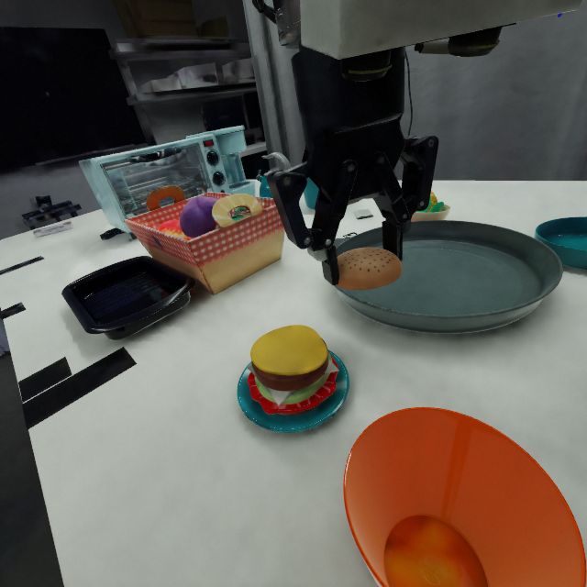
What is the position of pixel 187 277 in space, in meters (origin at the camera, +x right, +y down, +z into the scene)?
(-0.157, -0.024, 0.440)

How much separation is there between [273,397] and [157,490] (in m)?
0.104

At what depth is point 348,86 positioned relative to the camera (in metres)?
0.180

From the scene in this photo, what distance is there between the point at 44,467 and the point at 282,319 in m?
0.253

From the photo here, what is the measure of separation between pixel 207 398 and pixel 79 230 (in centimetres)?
102.5

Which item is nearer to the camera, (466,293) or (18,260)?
(466,293)

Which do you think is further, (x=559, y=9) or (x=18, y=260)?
(x=18, y=260)

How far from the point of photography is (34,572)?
2.744 feet

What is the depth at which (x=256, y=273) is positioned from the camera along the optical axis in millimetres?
489

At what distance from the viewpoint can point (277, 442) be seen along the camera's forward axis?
0.752 ft

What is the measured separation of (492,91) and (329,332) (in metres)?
1.204

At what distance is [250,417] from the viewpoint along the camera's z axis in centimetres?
24.0

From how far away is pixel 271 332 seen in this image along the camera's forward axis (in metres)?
0.273

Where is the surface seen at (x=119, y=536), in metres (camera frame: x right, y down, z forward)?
(-0.113, 0.157, 0.193)

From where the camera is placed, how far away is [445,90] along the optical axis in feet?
3.626

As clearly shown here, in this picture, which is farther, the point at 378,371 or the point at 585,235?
the point at 585,235

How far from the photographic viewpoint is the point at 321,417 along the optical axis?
230mm
